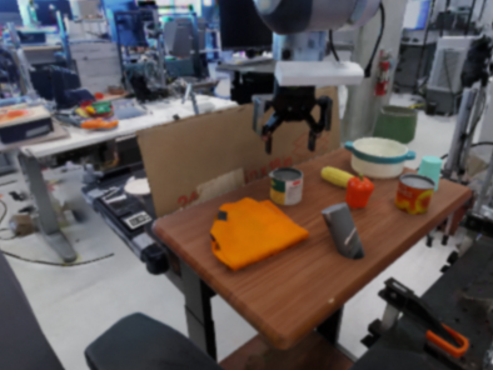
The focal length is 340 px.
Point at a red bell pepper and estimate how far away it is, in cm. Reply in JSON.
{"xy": [360, 188], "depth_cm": 64.4}
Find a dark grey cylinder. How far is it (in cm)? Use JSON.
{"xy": [348, 248], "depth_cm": 53.8}
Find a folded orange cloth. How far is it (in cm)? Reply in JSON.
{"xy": [238, 226], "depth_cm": 59.0}
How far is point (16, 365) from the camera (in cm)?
40.2
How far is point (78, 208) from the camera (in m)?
2.22
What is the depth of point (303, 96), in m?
0.62
